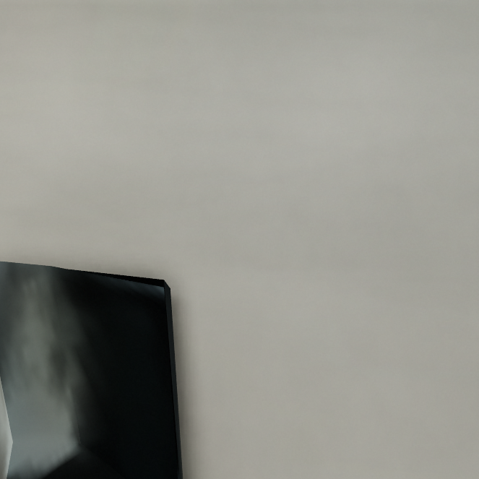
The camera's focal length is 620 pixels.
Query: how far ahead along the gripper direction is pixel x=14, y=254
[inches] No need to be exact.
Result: 3 in
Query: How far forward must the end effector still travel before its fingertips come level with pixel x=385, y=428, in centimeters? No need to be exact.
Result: 4 cm
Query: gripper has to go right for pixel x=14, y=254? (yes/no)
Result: no
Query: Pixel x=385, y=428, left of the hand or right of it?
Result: right
